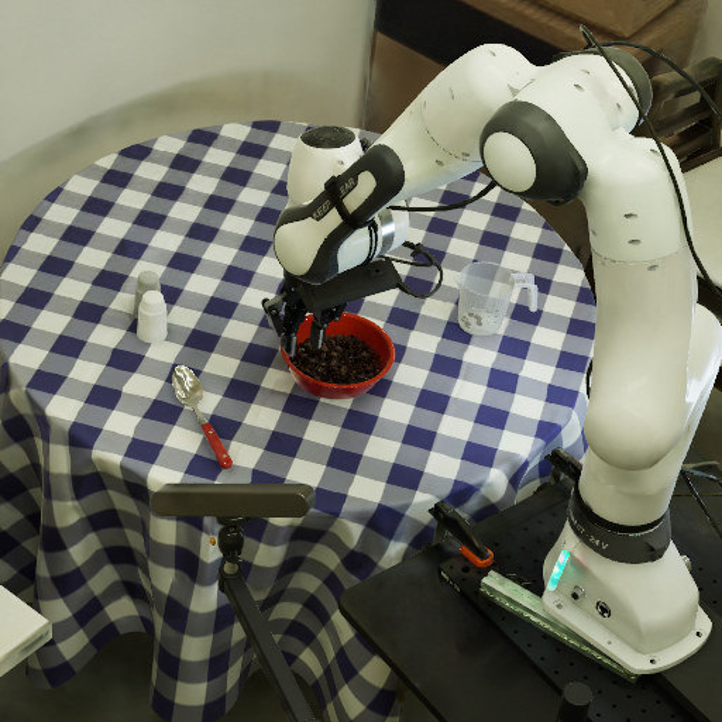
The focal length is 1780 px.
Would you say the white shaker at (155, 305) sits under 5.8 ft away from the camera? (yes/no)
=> No
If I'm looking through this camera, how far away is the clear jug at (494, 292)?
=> 8.8 ft
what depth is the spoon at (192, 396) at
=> 8.2 ft
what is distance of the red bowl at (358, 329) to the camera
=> 8.5 ft
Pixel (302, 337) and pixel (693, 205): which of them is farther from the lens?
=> Pixel (693, 205)
